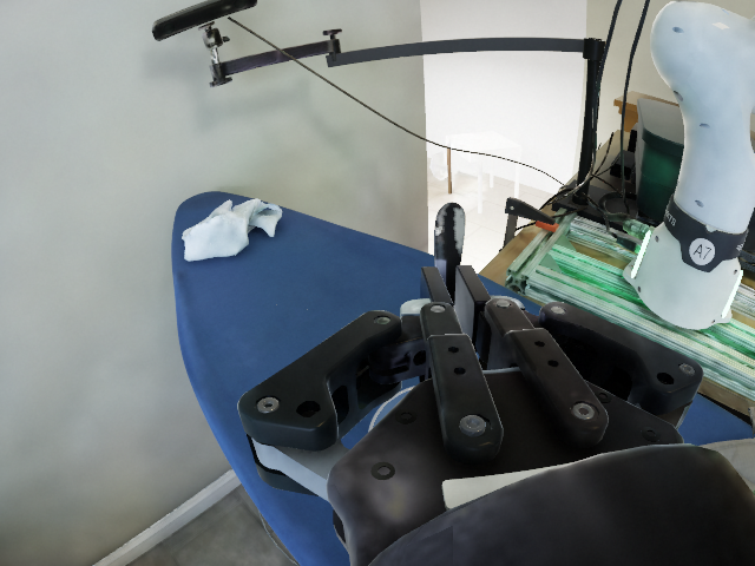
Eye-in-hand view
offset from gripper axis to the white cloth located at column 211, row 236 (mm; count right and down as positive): -245, 68
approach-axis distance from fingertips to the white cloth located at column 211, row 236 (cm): 30.7
